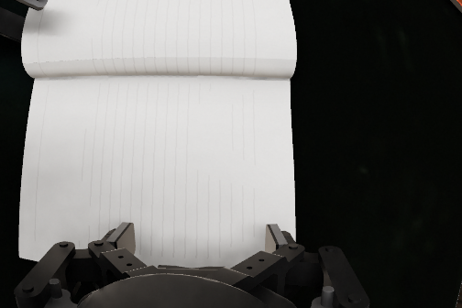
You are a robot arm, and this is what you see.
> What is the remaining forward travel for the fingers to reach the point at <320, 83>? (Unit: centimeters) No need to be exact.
4cm
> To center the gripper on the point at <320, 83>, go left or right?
Right
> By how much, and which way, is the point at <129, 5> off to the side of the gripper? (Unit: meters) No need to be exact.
0.05m to the left
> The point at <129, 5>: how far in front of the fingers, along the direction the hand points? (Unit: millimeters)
26mm
